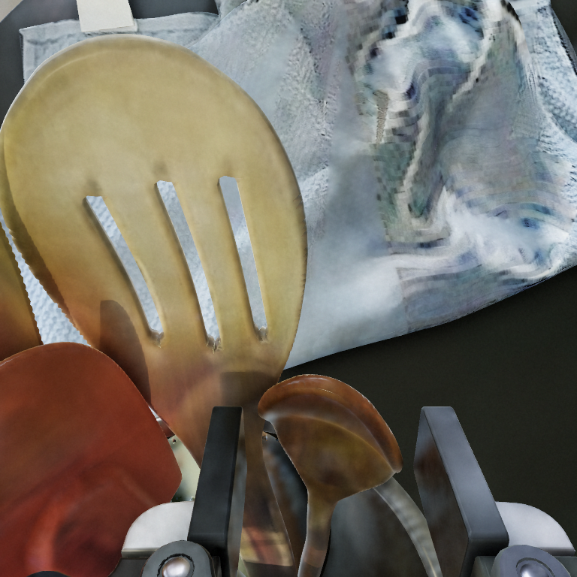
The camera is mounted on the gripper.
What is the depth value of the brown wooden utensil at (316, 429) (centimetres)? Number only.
14.2

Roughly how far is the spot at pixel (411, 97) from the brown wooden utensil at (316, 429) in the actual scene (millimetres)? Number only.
259

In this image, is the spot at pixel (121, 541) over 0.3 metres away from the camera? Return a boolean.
False

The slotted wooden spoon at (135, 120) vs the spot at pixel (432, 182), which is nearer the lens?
slotted wooden spoon at (135, 120)

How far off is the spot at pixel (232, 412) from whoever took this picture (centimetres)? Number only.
11.6

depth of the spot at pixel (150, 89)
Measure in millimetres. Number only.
81

